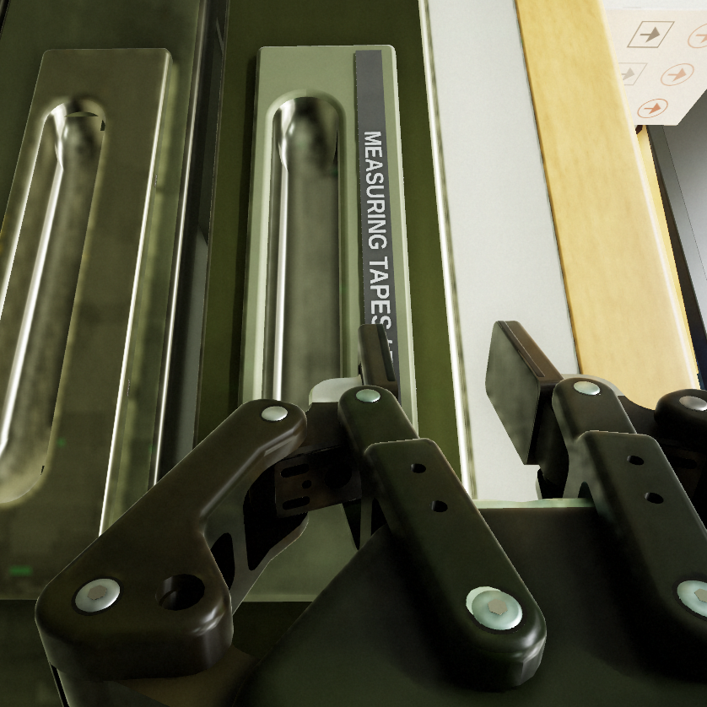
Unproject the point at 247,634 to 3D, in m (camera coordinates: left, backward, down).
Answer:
(0.028, -0.157, 0.075)

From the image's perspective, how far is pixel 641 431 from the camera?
119 millimetres

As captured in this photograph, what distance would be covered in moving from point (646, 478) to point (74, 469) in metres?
0.149

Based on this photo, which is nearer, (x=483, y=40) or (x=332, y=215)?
(x=332, y=215)

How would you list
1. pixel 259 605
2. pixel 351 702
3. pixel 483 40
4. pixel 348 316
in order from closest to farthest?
pixel 351 702 → pixel 259 605 → pixel 348 316 → pixel 483 40

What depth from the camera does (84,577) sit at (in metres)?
0.075

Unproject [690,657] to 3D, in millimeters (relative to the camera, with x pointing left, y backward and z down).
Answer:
(-37, -66, 33)

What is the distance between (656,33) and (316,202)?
8.10 inches

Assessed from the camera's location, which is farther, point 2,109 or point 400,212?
point 2,109

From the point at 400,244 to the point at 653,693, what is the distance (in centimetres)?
15.7

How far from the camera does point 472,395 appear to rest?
18.9 cm

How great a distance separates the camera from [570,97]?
238 mm

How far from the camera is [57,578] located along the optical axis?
75 millimetres

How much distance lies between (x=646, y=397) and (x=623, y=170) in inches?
3.45

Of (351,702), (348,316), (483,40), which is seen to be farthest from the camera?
(483,40)

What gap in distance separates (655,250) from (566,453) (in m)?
0.119

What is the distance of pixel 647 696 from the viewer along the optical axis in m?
0.065

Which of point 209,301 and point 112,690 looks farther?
point 209,301

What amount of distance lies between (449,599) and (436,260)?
150mm

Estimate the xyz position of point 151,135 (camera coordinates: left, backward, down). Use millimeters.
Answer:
(74, -220, -80)

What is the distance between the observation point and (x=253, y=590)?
159mm

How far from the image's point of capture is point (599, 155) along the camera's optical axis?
0.227m

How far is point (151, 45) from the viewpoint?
24.5 cm
